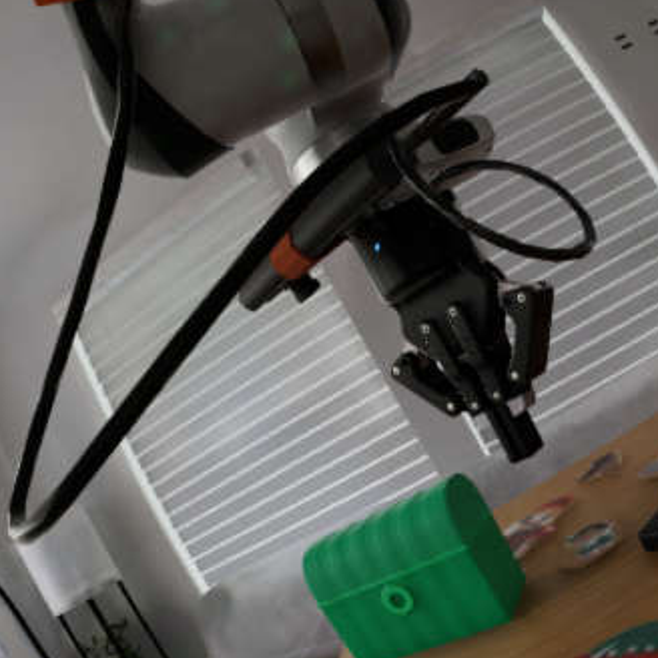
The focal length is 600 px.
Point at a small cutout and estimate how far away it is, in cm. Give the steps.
Pixel: (604, 534)
Opposite edges: (561, 557), (621, 527)
Span in the image = √((621 − 561)² + (557 − 527)²) = 67 px
True span ≈ 4.9 cm
Distance = focal length × true span / span in the image = 600 × 4.9 / 67 = 43.9 cm
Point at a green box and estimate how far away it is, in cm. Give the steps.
Pixel: (372, 580)
Opposite edges: (329, 620), (503, 537)
Span in the image = √((503 − 329)² + (620 − 537)²) = 193 px
True span ≈ 14.0 cm
Distance = focal length × true span / span in the image = 600 × 14.0 / 193 = 43.5 cm
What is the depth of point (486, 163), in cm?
30.4
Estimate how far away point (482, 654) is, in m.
0.347
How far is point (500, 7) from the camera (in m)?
1.539
